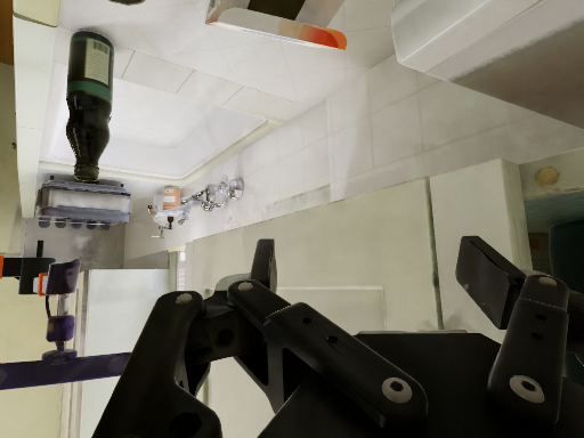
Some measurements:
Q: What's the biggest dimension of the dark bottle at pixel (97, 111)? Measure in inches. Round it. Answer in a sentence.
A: In the real world, the longest dimension of the dark bottle at pixel (97, 111) is about 9 inches.
